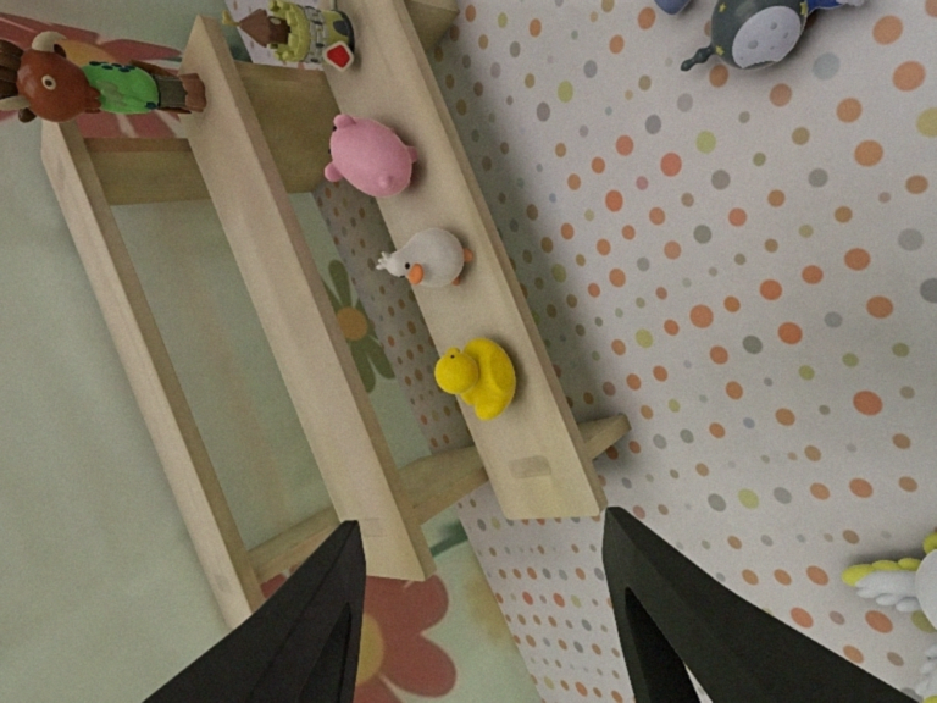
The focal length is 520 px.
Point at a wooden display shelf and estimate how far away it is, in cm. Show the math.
Position in the image: (251, 153)
Edges: (245, 62), (426, 520)
Apparent size = √((426 − 245)² + (520 − 62)²) = 492 px
True size ≈ 25.0 cm
Distance from the camera = focal length × true size / apparent size = 520 × 25.0 / 492 = 26.4 cm
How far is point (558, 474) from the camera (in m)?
0.25
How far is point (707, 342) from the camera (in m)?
0.24
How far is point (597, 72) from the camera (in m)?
0.24
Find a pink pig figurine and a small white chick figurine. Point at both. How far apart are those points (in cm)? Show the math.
Pink pig figurine: pixel (358, 154), depth ≈ 24.2 cm
Small white chick figurine: pixel (416, 261), depth ≈ 23.7 cm
Difference in the image plane ≈ 5.8 cm
Depth difference = 24.2 − 23.7 = 0.5 cm
Distance = √(difference in the image plane² + depth difference²) = √(5.8² + 0.5²) = 5.8 cm
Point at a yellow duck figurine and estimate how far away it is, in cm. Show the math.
Position in the image: (458, 371)
Edges: (447, 349), (511, 398)
Apparent size = √((511 − 447)² + (398 − 349)²) = 81 px
True size ≈ 3.8 cm
Distance from the camera = focal length × true size / apparent size = 520 × 3.8 / 81 = 24.4 cm
